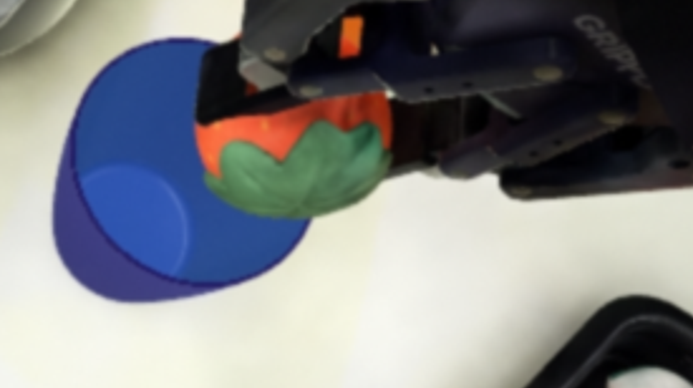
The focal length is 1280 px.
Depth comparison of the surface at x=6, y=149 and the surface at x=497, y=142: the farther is the surface at x=6, y=149.
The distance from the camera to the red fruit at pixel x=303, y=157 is 0.317 m.
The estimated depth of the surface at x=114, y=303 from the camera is 0.436 m.
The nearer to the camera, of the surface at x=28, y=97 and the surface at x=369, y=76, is the surface at x=369, y=76.
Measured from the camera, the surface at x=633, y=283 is 0.538 m away.
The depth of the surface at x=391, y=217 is 0.496 m.
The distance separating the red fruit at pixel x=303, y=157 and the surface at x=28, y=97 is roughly 0.165 m.
